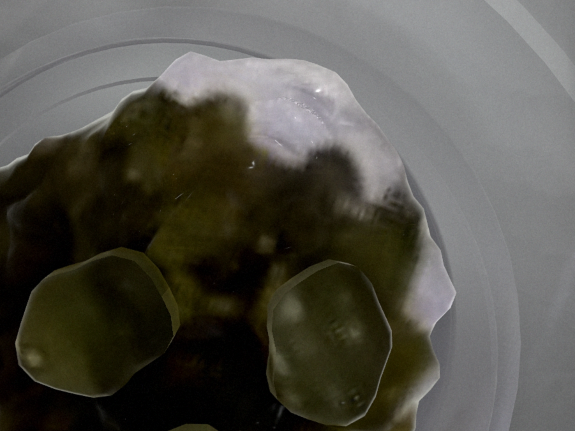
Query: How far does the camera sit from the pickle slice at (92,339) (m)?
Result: 0.130 m
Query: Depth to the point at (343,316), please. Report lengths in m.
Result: 0.135 m
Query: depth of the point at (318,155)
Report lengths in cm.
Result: 14.4 cm
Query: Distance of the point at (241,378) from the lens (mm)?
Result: 144 mm
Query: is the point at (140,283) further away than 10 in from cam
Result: no
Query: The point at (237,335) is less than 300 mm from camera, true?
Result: yes
